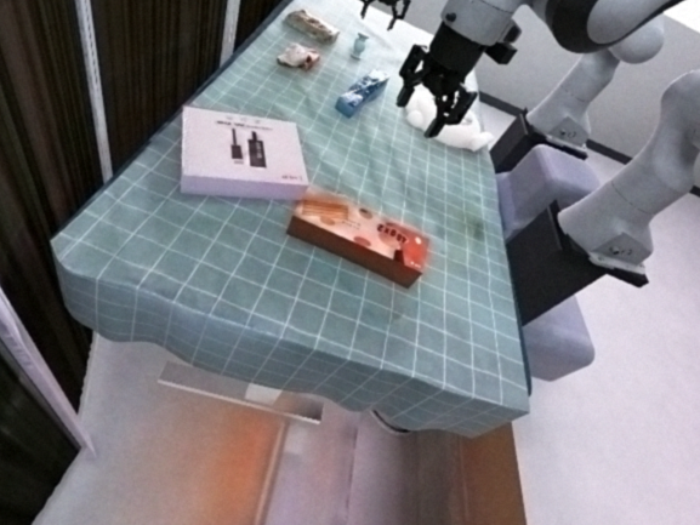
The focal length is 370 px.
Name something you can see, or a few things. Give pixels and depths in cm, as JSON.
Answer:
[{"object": "orange biscuit box", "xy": [368, 244], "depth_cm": 56.6}, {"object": "blue snack package", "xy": [379, 80], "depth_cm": 88.2}]

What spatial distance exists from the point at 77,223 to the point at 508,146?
1.23m

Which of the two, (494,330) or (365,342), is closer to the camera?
(365,342)

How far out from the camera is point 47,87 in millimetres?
484

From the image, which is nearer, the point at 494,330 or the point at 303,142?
the point at 494,330

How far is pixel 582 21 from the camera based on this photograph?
355 millimetres

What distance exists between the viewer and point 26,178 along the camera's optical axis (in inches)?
18.04

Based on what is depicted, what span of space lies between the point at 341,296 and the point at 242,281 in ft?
0.47

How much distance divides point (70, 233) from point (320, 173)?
15.44 inches

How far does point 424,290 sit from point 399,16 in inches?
32.41

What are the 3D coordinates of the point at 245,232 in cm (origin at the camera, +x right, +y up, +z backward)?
(-15.8, 5.5, -56.2)

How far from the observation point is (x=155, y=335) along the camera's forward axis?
0.56 m

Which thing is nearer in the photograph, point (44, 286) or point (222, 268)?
point (222, 268)

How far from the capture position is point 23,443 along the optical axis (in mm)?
578

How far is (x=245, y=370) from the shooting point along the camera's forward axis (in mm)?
578

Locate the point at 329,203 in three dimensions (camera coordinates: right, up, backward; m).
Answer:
(-0.032, 0.104, -0.585)

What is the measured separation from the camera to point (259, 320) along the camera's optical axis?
0.50m

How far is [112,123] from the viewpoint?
82.4 cm
